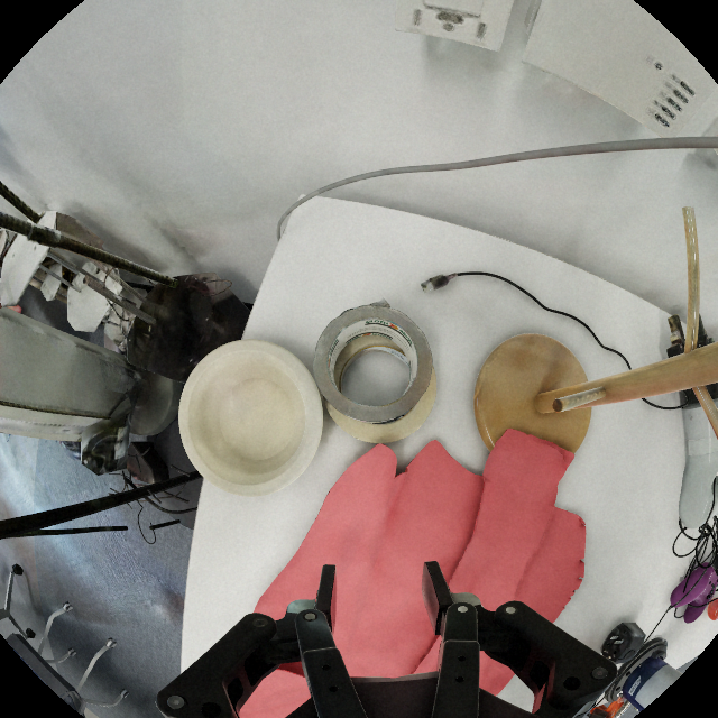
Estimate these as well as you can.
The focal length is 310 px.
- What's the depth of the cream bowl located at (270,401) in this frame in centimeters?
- ~32.9 cm.
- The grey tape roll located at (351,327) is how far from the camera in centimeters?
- ~27.6 cm.
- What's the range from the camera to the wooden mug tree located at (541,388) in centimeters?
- ~31.3 cm.
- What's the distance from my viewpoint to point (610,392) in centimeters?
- ~18.6 cm.
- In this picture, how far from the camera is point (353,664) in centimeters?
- ~24.6 cm.
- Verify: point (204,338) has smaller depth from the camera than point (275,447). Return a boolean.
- False
